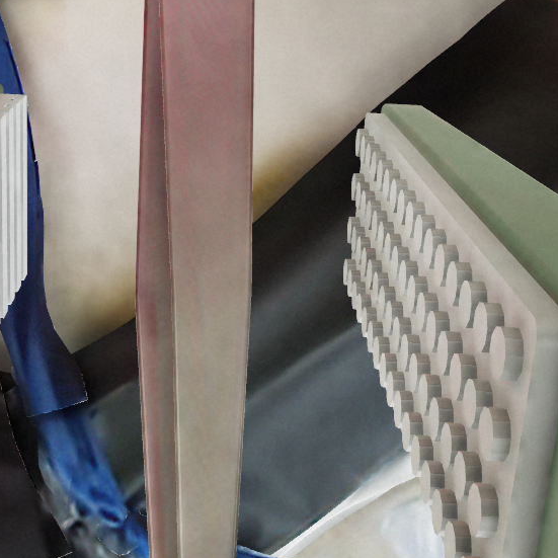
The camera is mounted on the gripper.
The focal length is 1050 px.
Q: How far away does the scissors @ (205,379) sit from the point where this was shot in centimeters? Leave out the unit.
A: 11
Q: How far away does the spot at pixel (360,248) sit from the point where this was shot in centimeters? Leave out the unit.
A: 11
Q: How far away does the spot at pixel (182,43) sit from the point where this was shot in centimeters? Leave out the unit.
A: 13
Q: How far away does the spot at pixel (421,242) sit from the point where this was shot in centimeters? Leave out the unit.
A: 8
Q: How far away does the spot at pixel (161,210) sit from the point where this was shot in centimeters? Leave out the unit.
A: 12
Q: How far away does the spot at pixel (215,314) sit from the point where this was shot in centimeters? Leave out the unit.
A: 12
Q: Checking: how far is the spot at pixel (121,314) from my camera right now in centimeters? Leave out the unit.
A: 28
Q: the depth at the spot at pixel (146,76) in centimeters? Leave out the unit.
A: 13
